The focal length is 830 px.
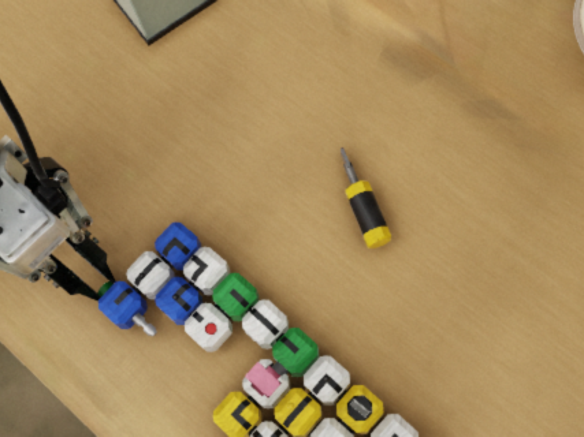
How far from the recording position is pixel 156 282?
2.100 ft

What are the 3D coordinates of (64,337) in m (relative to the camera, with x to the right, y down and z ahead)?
(-0.182, 0.096, 0.659)

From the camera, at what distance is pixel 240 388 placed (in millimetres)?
636

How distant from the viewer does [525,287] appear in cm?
64.5

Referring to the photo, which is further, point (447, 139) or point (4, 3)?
point (4, 3)

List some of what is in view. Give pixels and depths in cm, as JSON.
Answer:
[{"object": "screwdriver", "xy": [376, 231], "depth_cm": 64.7}, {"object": "blue white blocks", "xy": [185, 313], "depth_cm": 63.2}, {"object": "green white blocks", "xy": [286, 350], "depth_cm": 61.3}, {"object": "yellow white blocks", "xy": [296, 418], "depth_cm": 59.6}, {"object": "pink block", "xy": [259, 378], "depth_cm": 60.8}]

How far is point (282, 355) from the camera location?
61.2 centimetres

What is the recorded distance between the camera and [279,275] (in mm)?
663

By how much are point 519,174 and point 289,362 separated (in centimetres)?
24.3

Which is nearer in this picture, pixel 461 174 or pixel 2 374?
pixel 461 174

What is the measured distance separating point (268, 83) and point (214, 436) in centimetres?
30.1

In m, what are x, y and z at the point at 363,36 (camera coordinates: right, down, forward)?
(0.062, -0.160, 0.728)

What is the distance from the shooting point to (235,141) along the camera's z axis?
27.73 inches

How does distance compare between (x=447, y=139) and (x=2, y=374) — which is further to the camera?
(x=2, y=374)

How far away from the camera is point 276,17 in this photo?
741 millimetres

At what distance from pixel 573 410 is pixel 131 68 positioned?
0.462 meters

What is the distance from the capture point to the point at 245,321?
2.044 feet

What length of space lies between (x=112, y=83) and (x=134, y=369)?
0.256m
